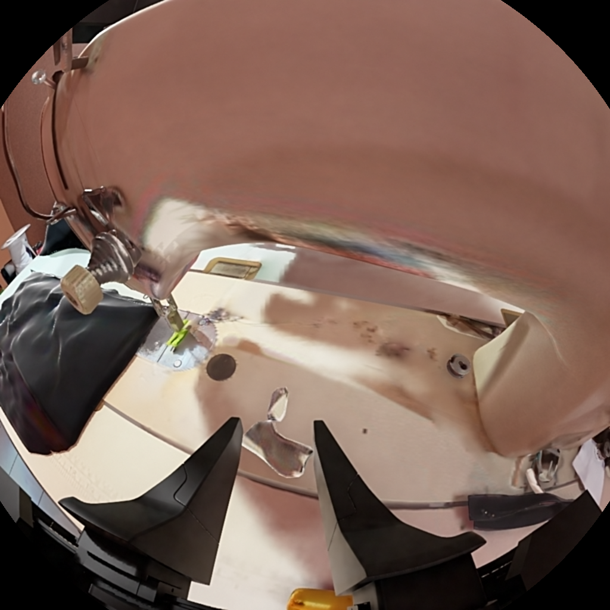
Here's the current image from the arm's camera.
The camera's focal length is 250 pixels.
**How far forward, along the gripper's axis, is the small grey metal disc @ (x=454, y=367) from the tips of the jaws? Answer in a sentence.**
Looking down the gripper's axis, the fingertips are behind the small grey metal disc @ (x=454, y=367) by 7.3 centimeters.

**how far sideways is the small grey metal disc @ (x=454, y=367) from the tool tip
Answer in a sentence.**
In the left-right direction, the small grey metal disc @ (x=454, y=367) is displaced from the claw by 13.8 centimeters right.

